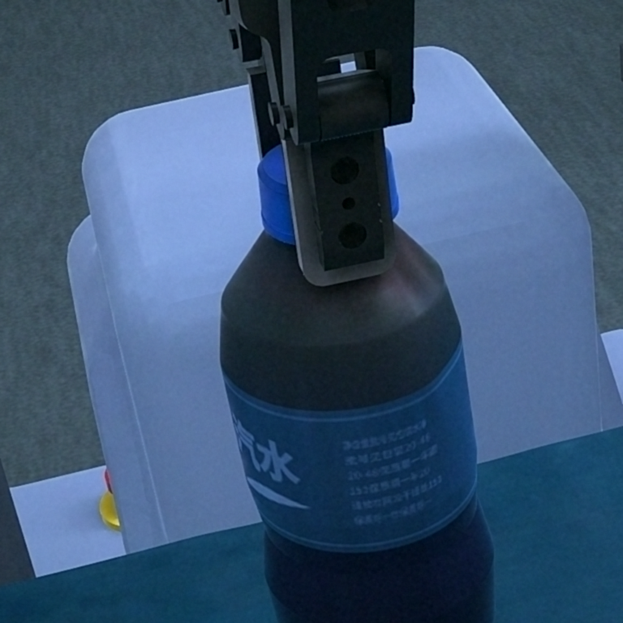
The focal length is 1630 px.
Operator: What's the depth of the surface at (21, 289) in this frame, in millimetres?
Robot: 2277
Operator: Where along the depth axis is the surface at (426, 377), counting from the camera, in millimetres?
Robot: 388
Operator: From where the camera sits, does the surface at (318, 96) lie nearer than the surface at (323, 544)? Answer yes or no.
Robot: Yes.
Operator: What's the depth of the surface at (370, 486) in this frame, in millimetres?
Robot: 396
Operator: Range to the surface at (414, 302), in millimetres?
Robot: 385
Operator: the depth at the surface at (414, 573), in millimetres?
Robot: 414
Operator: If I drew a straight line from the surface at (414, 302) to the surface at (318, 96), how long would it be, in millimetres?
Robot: 74
